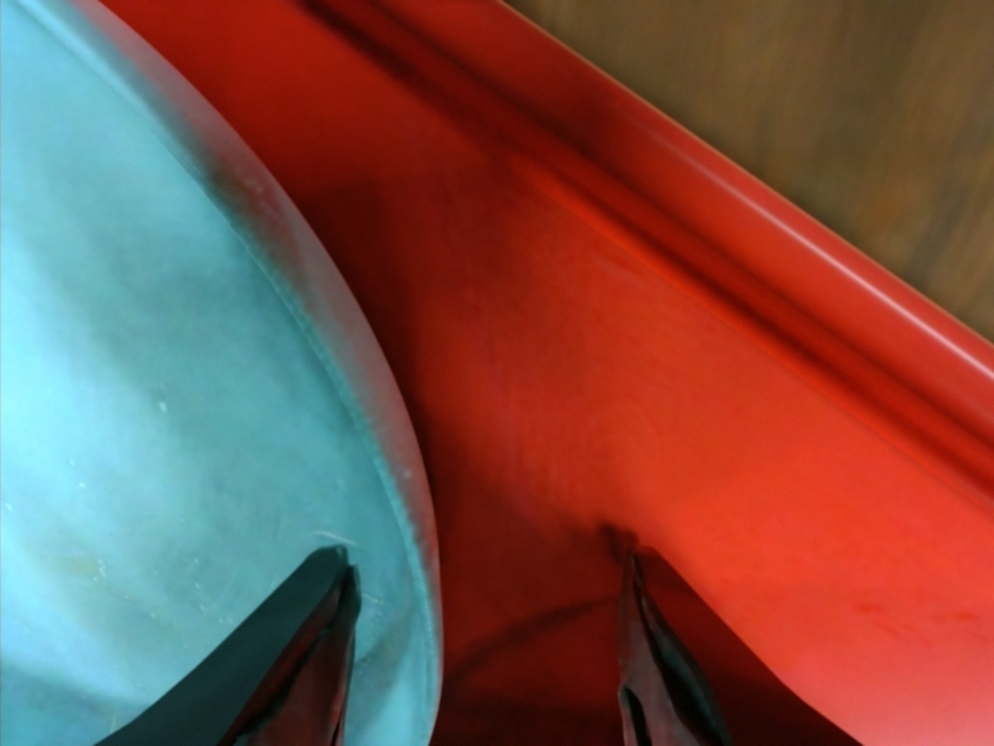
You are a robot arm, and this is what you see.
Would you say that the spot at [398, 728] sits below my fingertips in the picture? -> Yes
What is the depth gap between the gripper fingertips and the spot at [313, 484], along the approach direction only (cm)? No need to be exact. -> 2 cm
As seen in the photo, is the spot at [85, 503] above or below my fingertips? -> Above
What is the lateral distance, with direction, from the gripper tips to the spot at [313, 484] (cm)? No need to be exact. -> 3 cm left
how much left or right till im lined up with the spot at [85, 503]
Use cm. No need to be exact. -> 7 cm left
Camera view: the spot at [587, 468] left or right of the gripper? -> Right
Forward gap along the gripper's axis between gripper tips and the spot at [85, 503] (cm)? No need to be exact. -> 3 cm
